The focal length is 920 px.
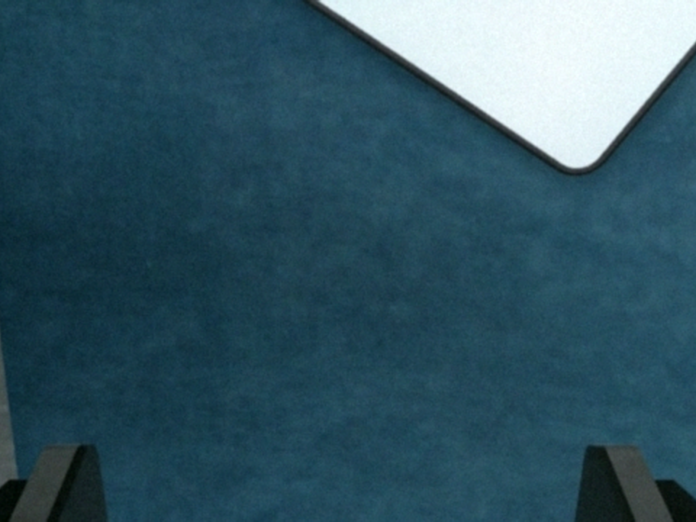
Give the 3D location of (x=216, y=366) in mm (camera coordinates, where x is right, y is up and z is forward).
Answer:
(-57, -46, 399)

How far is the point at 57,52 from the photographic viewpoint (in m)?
0.341

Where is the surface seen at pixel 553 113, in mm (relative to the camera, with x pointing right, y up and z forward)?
(77, 55, 345)

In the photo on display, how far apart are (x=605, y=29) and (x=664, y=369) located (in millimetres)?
153

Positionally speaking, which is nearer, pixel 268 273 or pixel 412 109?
pixel 412 109

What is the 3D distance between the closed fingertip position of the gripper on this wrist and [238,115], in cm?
22.7

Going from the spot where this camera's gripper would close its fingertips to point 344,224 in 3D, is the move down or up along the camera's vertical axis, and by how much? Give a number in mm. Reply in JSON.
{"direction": "up", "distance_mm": 50}

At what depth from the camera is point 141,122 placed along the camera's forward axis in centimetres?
35.2

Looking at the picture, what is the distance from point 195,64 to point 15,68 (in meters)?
0.068

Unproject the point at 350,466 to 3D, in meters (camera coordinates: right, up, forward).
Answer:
(0.001, -0.094, 0.422)

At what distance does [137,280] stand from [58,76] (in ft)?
0.291

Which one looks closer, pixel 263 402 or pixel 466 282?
pixel 466 282

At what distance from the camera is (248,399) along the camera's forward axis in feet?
1.335

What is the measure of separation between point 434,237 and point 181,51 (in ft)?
0.401

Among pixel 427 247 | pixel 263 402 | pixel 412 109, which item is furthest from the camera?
pixel 263 402

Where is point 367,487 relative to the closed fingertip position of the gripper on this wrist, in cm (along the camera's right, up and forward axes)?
(1.0, -7.1, 28.1)

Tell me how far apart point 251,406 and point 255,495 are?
5.0 cm

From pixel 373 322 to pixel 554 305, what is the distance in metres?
0.076

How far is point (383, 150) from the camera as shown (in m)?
0.356

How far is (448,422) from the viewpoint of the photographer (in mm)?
411

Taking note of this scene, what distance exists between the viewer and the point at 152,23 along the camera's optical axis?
1.101 feet

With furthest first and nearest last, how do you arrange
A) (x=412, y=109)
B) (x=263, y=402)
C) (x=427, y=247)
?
(x=263, y=402)
(x=427, y=247)
(x=412, y=109)

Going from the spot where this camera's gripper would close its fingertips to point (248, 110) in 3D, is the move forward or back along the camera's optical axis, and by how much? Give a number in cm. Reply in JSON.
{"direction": "forward", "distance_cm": 20.3}

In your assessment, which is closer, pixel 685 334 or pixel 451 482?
pixel 685 334

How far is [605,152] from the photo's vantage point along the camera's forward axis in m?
0.350

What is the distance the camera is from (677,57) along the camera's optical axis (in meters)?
0.335

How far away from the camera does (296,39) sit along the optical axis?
1.107ft
